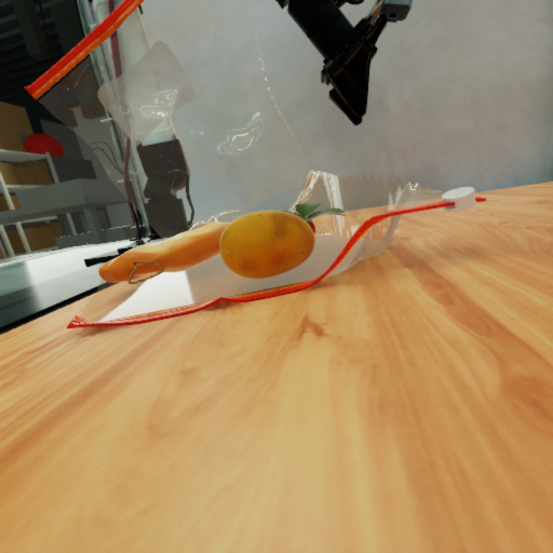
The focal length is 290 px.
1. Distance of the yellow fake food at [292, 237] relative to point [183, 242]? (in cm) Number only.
10.5
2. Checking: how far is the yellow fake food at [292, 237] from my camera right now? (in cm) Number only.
18.9
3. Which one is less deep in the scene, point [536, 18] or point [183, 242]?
point [183, 242]
